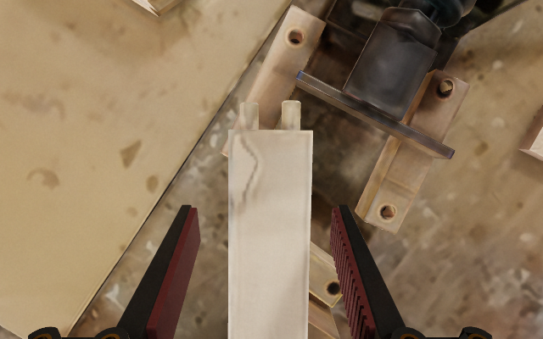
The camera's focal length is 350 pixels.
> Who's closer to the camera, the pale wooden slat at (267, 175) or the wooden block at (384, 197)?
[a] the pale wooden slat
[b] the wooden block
a
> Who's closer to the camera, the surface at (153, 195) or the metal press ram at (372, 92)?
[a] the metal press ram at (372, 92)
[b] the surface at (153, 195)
a
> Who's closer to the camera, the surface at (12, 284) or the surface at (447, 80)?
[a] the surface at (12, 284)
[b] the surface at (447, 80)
b
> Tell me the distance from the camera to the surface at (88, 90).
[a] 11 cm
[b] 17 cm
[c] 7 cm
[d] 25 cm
d
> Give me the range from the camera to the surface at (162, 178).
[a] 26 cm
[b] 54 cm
a
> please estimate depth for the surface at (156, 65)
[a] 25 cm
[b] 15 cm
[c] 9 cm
a
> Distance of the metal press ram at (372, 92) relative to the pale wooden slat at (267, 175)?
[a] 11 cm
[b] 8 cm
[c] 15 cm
b
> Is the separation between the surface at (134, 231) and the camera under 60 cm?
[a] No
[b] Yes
b
